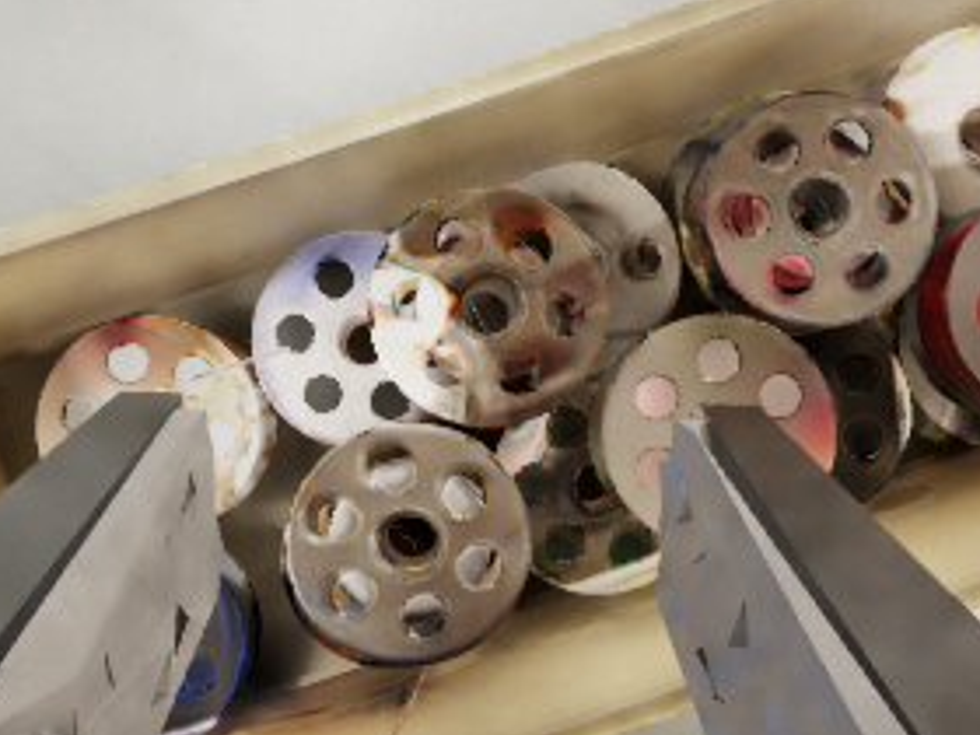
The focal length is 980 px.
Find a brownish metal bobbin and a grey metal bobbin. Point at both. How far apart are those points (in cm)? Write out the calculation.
Brownish metal bobbin: pixel (488, 267), depth ≈ 10.5 cm
Grey metal bobbin: pixel (775, 250), depth ≈ 10.7 cm
Difference across the image ≈ 3.1 cm
Depth difference = 10.7 - 10.5 = 0.2 cm
Distance = sqrt(difference across the image^2 + depth difference^2) = sqrt(3.1^2 + 0.2^2) = 3.1 cm
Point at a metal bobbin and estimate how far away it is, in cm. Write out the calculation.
Position in the image: (453, 589)
Edge pixels: (322, 631), (494, 458)
Size in the image = sqrt((494 - 322)^2 + (631 - 458)^2) = 244 px
Physical size ≈ 2.6 cm
Depth = focal length * physical size / size in the image = 980 * 2.6 / 244 = 10.4 cm
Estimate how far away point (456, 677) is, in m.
0.11
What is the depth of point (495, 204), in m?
0.11
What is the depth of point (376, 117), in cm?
8.9
